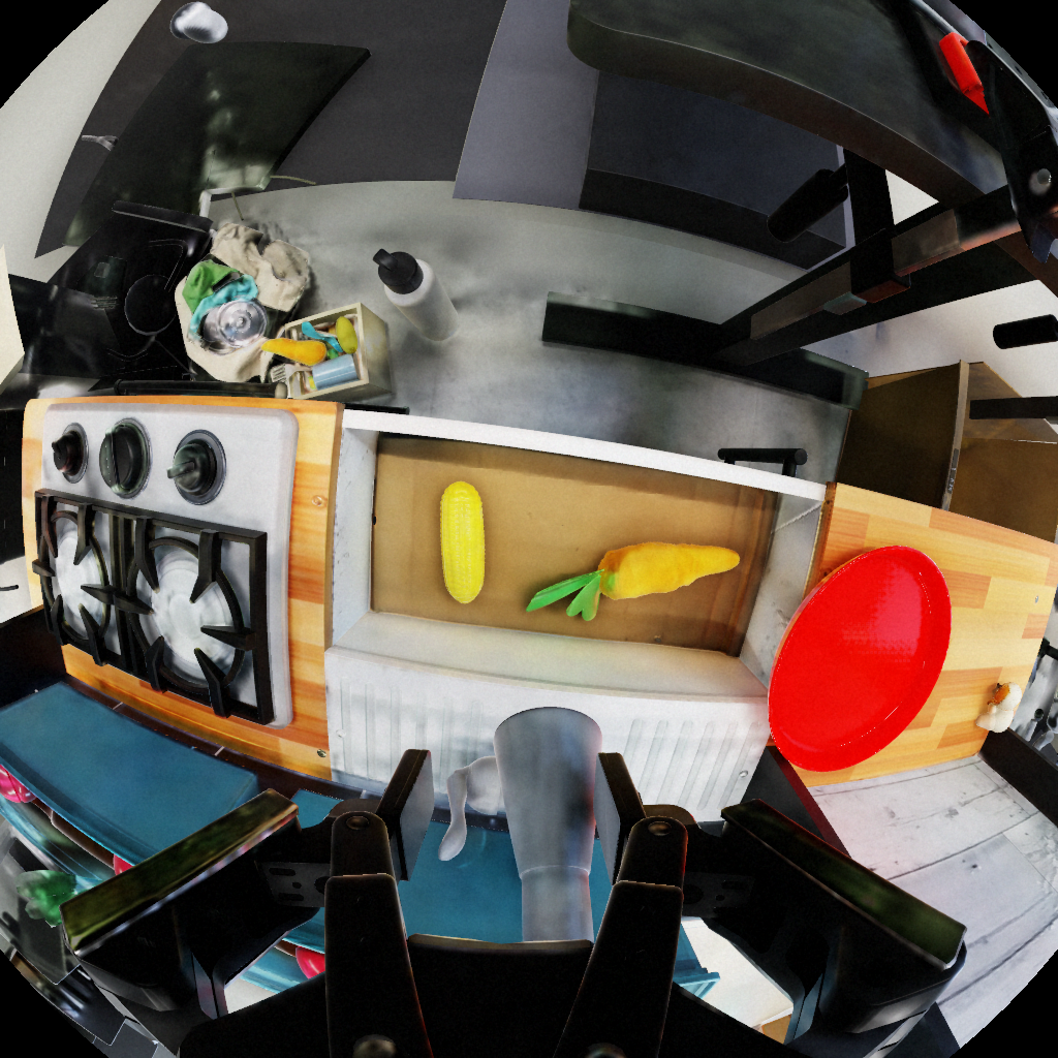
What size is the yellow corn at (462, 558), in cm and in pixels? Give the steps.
Actual span ≈ 9.1 cm
Edges: (462, 481), (462, 603)
Span in the image = 603 - 481 = 122 px
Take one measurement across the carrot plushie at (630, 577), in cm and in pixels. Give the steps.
Actual span ≈ 3.8 cm
Edges: (620, 548), (637, 597)
Span in the image = √((637 - 620)² + (597 - 548)²) = 52 px
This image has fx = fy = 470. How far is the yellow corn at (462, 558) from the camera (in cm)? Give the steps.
Distance = focal length × actual span / span in the image = 470 × 9.1 / 122 = 35.1 cm
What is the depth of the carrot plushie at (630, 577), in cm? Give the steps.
Distance = focal length × actual span / span in the image = 470 × 3.8 / 52 = 34.3 cm
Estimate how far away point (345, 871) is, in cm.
6.3
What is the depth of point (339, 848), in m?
0.069
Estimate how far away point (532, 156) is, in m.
0.706
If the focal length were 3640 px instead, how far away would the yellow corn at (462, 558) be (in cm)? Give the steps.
Distance = focal length × actual span / span in the image = 3640 × 9.1 / 122 = 271.5 cm
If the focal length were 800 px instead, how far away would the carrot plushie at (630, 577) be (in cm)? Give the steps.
Distance = focal length × actual span / span in the image = 800 × 3.8 / 52 = 58.5 cm
